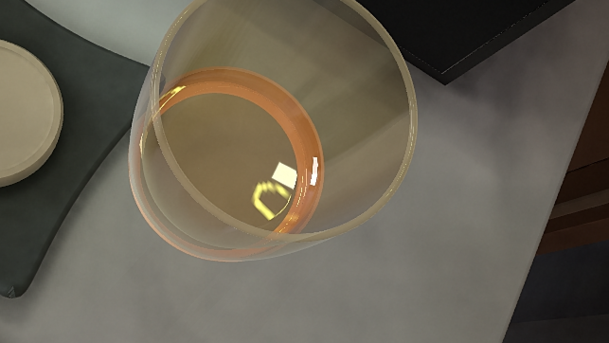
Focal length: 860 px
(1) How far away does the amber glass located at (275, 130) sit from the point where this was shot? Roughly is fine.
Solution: ~29 centimetres.
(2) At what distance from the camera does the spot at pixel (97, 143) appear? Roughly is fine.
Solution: ~27 centimetres.
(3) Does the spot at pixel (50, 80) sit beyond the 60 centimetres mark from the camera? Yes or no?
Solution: No.
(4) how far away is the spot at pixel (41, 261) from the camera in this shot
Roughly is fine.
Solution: ~25 centimetres.
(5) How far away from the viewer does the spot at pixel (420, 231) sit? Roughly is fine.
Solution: ~31 centimetres.
